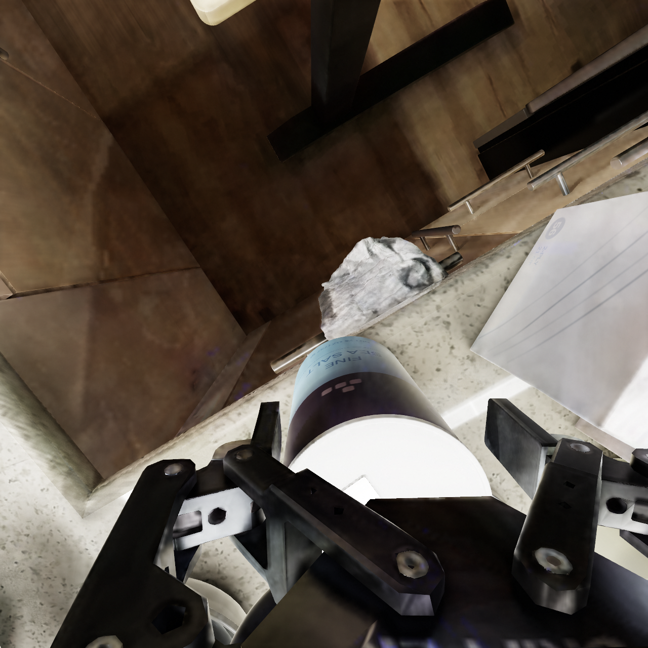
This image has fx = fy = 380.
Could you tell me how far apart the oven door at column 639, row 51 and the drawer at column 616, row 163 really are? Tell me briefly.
Roughly 36.4 cm in a straight line.
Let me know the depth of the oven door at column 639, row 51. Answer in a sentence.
Its depth is about 53.5 cm.
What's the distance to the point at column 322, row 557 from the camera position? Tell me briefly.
About 7.8 cm.
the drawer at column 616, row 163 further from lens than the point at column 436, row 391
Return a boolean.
true
